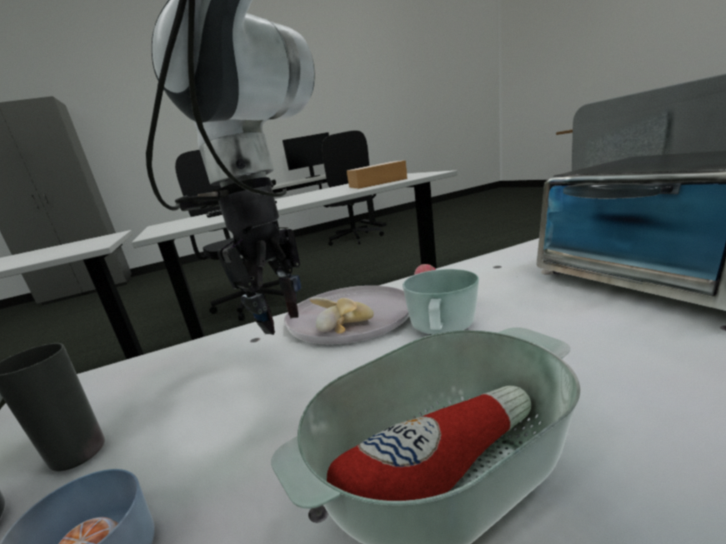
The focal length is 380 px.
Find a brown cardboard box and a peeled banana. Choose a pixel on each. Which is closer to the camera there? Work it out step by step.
Brown cardboard box: at (383, 172), depth ≈ 188.0 cm
Peeled banana: at (342, 311), depth ≈ 70.8 cm
Depths: 70.8 < 188.0
Closer to the camera: peeled banana
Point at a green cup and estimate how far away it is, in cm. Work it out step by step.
Location: (424, 299)
Edge pixels: (406, 305), (477, 296)
Span in pixels = sqrt((477 - 406)^2 + (305 - 296)^2) = 72 px
Actual span ≈ 11.6 cm
Depth = focal length * actual span / span in pixels = 380 * 11.6 / 72 = 61.2 cm
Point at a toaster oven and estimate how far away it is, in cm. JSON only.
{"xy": [670, 213], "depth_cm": 55.2}
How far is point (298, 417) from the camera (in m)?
0.502
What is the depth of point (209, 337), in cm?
81.8
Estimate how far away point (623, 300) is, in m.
0.642
